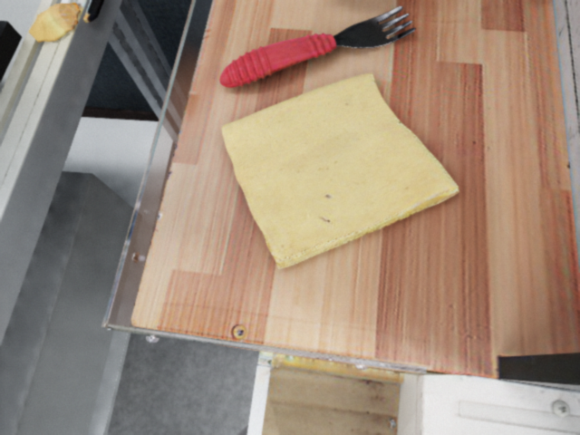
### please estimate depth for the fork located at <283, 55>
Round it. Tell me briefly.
27 centimeters.

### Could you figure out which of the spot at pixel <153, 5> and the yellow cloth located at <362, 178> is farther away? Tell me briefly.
I think the spot at pixel <153, 5>.

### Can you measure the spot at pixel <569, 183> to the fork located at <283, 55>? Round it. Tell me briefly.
Somewhere around 20 centimeters.

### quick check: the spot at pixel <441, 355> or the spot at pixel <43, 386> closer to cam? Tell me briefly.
It looks like the spot at pixel <441, 355> is nearer.

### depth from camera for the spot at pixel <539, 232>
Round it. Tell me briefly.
23 centimeters, roughly.

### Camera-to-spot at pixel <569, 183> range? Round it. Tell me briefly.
About 24 centimeters from the camera.

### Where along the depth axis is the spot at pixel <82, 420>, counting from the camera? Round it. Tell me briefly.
The spot at pixel <82, 420> sits about 53 centimeters away.

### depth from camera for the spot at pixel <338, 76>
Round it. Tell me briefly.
It's about 28 centimeters away.

